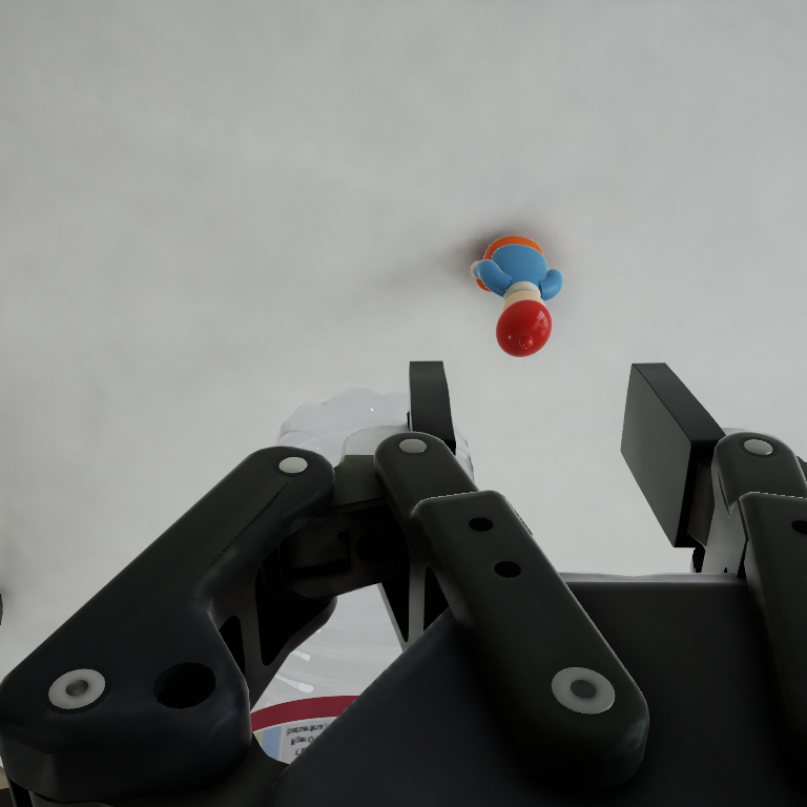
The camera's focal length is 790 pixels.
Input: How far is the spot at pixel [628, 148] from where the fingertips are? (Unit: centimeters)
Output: I estimate 6.3 centimeters.
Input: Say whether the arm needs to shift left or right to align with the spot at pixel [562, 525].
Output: Right.
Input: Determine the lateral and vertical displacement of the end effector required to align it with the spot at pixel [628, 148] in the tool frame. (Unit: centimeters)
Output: It's 2.4 centimeters to the right and 4.7 centimeters up.
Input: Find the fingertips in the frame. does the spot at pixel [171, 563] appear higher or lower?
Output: The spot at pixel [171, 563] is lower in the frame.
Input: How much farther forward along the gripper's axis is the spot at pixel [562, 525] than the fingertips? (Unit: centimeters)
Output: 8.3 centimeters in the pointing direction.
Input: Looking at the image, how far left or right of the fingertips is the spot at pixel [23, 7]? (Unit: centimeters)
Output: Roughly 10.4 centimeters to the left.
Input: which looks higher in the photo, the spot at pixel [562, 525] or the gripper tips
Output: In the photo, the gripper tips appear higher than the spot at pixel [562, 525].
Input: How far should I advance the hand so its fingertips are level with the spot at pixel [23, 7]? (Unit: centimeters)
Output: 2.6 centimeters.
